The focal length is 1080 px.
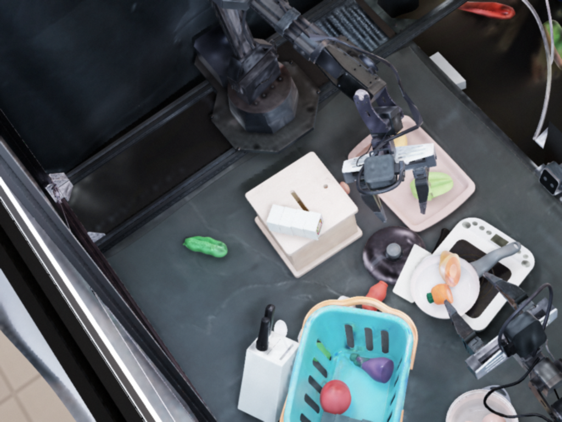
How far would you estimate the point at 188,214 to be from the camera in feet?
6.75

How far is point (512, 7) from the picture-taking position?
7.931 ft

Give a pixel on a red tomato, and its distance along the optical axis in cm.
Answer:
[331,399], 179.9 cm

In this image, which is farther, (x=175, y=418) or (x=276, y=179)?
(x=276, y=179)

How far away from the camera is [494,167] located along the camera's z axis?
6.549 ft

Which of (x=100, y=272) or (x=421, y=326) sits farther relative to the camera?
(x=421, y=326)

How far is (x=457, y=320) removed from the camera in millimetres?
1582

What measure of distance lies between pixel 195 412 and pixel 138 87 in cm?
71.6

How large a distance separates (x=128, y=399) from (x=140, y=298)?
1473mm

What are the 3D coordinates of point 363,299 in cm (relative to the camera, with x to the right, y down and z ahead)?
(13.6, 14.7, 178.9)

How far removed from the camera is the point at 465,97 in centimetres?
207.4

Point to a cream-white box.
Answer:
(297, 179)

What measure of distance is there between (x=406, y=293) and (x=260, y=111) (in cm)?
43.5

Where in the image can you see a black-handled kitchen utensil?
[265, 324]

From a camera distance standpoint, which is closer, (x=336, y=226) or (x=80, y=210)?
(x=336, y=226)

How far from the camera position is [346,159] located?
6.740 feet

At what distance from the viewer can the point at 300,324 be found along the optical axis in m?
1.92

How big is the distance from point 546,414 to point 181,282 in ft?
2.26

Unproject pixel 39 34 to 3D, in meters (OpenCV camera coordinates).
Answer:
(-0.404, -0.295, 1.799)

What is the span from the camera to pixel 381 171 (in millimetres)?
1636

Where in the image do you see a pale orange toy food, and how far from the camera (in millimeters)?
[449, 270], 1850 millimeters
